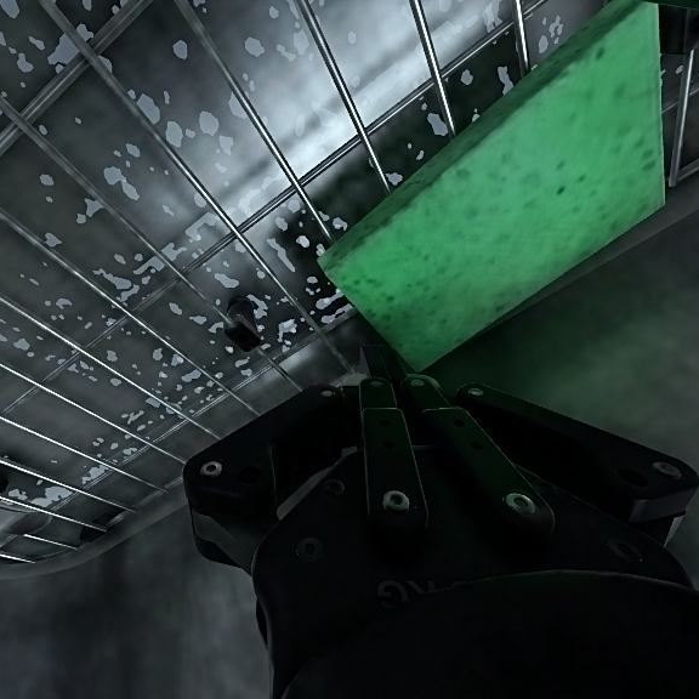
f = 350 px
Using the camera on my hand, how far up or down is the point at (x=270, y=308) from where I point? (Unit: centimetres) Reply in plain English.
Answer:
Shift 2.2 centimetres up to line up.
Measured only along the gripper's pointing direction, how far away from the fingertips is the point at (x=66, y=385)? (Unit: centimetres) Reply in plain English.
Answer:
About 0.8 centimetres.
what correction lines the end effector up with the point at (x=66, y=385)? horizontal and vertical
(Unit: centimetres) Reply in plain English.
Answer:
Move 16.1 centimetres to the left and 1.8 centimetres down.
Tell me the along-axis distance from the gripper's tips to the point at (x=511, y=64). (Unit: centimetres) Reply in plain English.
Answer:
It's 1.6 centimetres.
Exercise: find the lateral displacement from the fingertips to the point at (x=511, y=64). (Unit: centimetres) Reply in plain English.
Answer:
For the point at (x=511, y=64): 4.7 centimetres to the right.
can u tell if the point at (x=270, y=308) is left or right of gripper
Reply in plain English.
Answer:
left
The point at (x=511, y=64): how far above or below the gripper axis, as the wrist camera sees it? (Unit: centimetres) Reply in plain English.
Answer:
Just 12.1 centimetres up.
